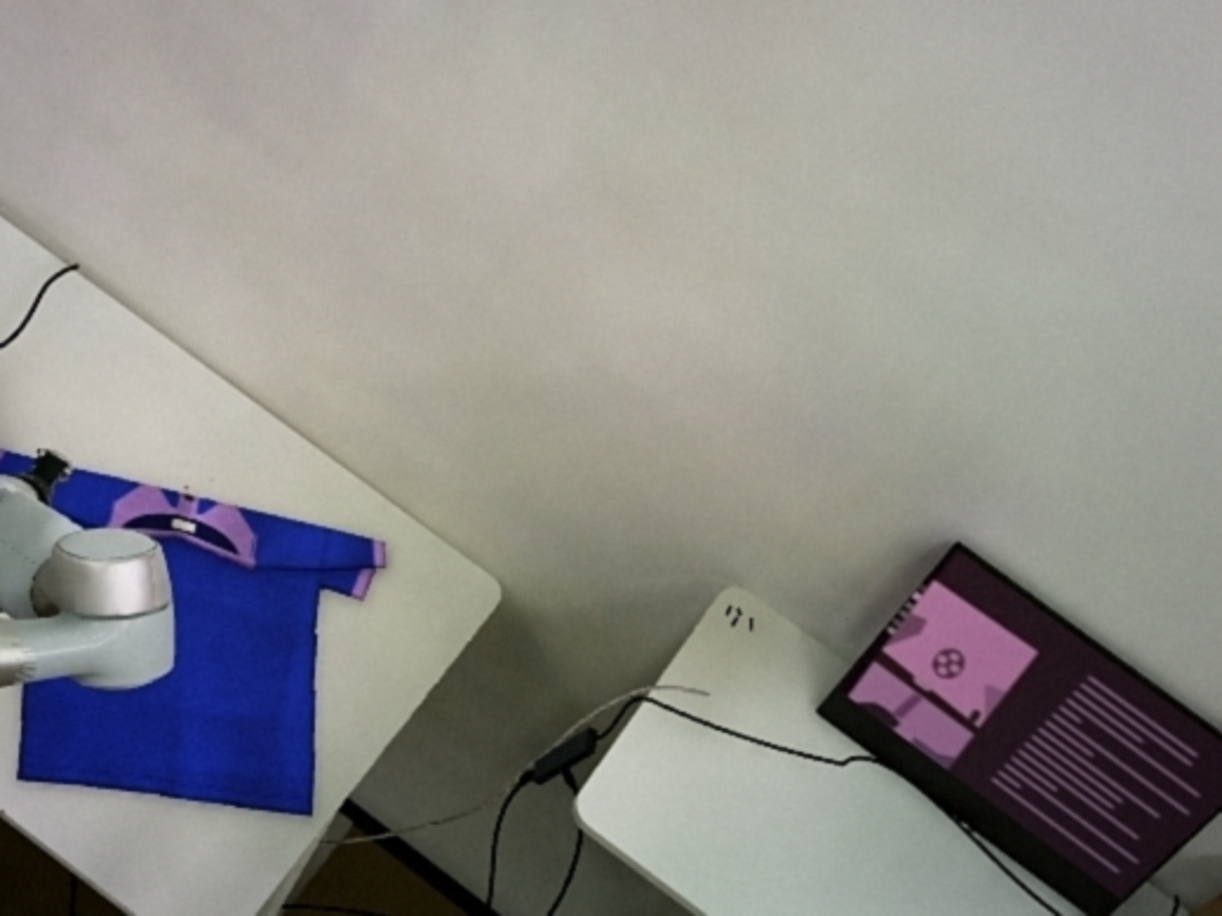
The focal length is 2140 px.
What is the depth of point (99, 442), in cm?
249.7
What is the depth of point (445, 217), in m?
2.201
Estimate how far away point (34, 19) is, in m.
2.374
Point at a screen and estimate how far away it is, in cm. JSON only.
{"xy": [1140, 776], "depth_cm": 209.6}
